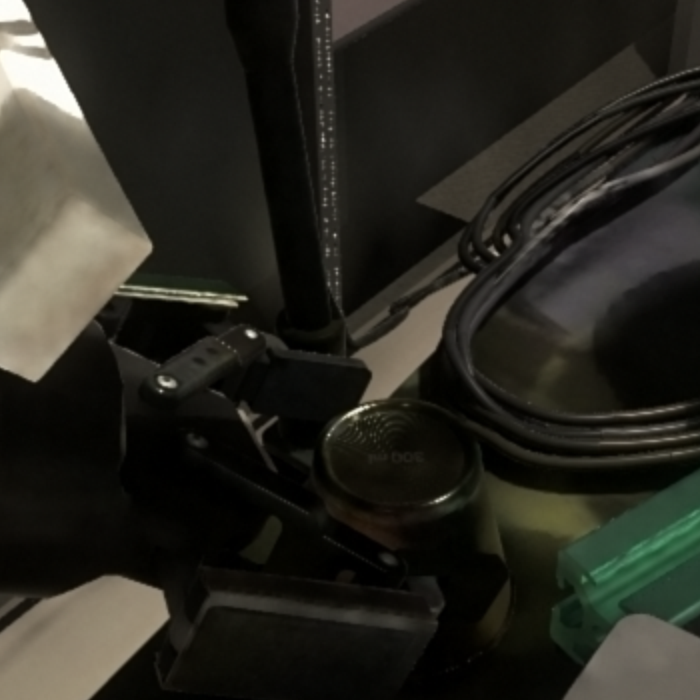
Q: Between pixel 303,225 and pixel 77,643, which is at greater depth?
A: pixel 77,643
Q: Between pixel 49,503 and pixel 55,209, which is at greater depth?
A: pixel 49,503
Q: Between pixel 21,53 and pixel 325,561, which is at greater depth?
A: pixel 325,561
